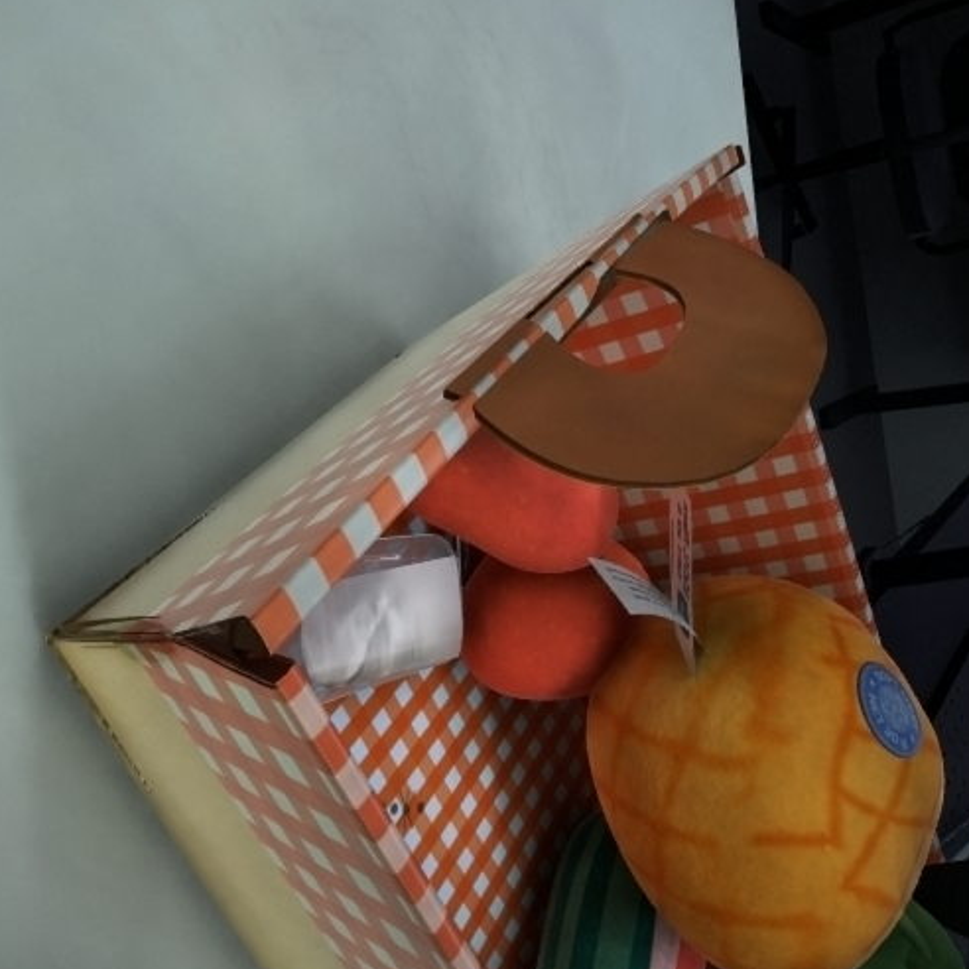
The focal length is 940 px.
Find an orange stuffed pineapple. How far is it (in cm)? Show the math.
Location: (798, 749)
Edges: (594, 787), (939, 744)
Apparent span = √((939 - 594)² + (787 - 744)²) = 348 px
True span ≈ 8.4 cm
Depth = focal length · true span / apparent span = 940 · 8.4 / 348 = 22.7 cm
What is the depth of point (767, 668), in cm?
21.8
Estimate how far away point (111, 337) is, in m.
0.20
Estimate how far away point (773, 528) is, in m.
0.26
